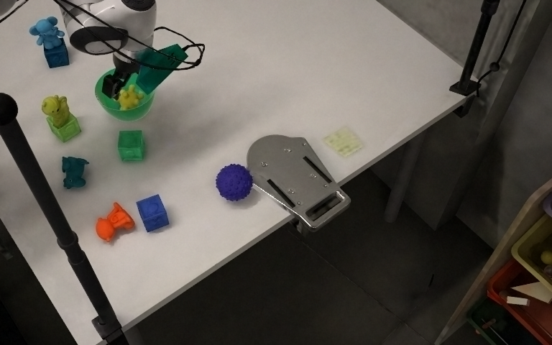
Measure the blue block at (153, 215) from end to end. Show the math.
Physical size: about 7.5 cm
Opposite edges: (147, 197), (158, 228)
Size in the image = sqrt((158 - 147)^2 + (228 - 197)^2) = 33 px
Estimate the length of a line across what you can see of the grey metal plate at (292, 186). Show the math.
Physical size: about 16.2 cm
Opposite edges: (269, 199), (320, 160)
Size in the image = sqrt((320 - 269)^2 + (199 - 160)^2) = 64 px
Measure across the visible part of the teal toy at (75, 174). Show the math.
Physical size: about 6.8 cm
Opposite edges: (75, 157), (75, 186)
Size in the image = 186 - 157 = 29 px
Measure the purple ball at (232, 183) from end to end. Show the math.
Physical size: about 8.3 cm
Opposite edges: (221, 195), (247, 169)
Size in the image = sqrt((247 - 221)^2 + (195 - 169)^2) = 37 px
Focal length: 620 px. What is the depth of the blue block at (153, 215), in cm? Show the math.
Distance = focal length * physical size / size in the image = 620 * 7.5 / 33 = 140.9 cm
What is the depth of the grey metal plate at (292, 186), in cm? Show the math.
Distance = focal length * physical size / size in the image = 620 * 16.2 / 64 = 156.9 cm
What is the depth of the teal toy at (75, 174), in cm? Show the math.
Distance = focal length * physical size / size in the image = 620 * 6.8 / 29 = 145.4 cm
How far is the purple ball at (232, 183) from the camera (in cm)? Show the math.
Distance = focal length * physical size / size in the image = 620 * 8.3 / 37 = 139.1 cm
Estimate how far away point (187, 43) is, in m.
1.755
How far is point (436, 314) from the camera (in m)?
2.081
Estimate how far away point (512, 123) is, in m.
1.835
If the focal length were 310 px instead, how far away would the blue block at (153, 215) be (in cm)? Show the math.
Distance = focal length * physical size / size in the image = 310 * 7.5 / 33 = 70.5 cm
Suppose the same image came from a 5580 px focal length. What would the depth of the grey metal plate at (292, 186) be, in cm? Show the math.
Distance = focal length * physical size / size in the image = 5580 * 16.2 / 64 = 1412.4 cm
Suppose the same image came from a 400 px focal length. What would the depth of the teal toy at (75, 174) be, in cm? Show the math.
Distance = focal length * physical size / size in the image = 400 * 6.8 / 29 = 93.8 cm
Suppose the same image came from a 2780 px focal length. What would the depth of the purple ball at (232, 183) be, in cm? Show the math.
Distance = focal length * physical size / size in the image = 2780 * 8.3 / 37 = 623.6 cm
